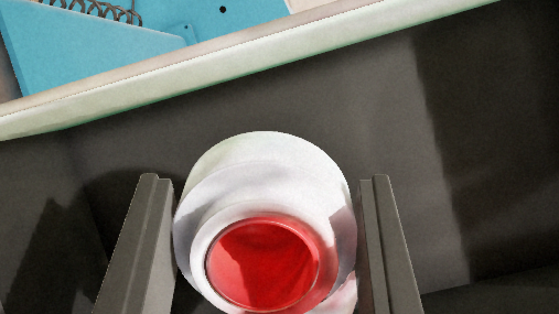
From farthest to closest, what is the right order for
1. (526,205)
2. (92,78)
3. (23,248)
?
1. (526,205)
2. (23,248)
3. (92,78)

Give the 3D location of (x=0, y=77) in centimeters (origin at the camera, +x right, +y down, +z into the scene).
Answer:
(-23.4, -6.7, 45.4)

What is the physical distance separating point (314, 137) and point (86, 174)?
3.17 inches

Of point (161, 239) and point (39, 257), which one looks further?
point (39, 257)

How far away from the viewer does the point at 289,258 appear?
0.144m

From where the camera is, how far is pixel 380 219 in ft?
0.387

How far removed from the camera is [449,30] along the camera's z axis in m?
0.165

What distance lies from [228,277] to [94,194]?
0.253ft

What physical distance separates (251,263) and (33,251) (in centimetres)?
6.3

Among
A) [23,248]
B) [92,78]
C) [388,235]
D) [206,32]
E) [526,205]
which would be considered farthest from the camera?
[206,32]

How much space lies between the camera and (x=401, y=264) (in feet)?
0.360

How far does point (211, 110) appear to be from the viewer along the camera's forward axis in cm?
17.9

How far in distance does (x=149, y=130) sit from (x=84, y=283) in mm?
54

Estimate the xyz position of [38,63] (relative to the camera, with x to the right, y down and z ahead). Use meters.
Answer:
(-0.223, -0.087, 0.499)

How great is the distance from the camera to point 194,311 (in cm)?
19.0

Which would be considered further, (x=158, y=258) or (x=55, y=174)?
(x=55, y=174)

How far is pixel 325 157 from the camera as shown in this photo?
0.138 metres

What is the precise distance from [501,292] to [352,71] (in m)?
0.083

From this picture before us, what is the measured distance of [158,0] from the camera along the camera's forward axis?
1.006 m

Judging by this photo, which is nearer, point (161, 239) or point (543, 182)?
point (161, 239)

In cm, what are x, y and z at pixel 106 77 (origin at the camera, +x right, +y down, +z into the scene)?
(-2.8, -1.3, 8.6)

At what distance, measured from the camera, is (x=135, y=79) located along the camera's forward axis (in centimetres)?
9.2

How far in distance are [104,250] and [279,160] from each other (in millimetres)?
97
